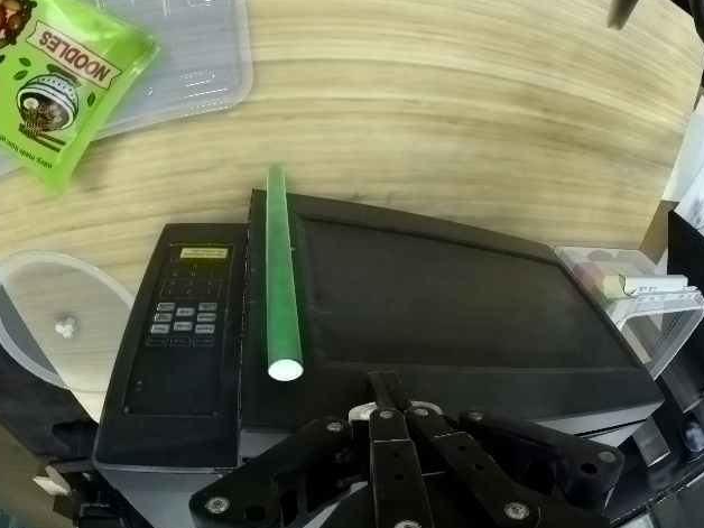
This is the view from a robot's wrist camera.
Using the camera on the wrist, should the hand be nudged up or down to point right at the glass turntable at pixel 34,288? Up.
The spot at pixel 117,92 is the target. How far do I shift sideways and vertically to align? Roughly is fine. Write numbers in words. Seven inches left and seven inches up.
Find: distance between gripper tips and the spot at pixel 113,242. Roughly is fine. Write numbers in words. Thirteen inches.
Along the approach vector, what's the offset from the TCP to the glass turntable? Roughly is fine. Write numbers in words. Eight inches.
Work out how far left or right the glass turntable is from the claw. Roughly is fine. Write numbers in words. Fourteen inches left.
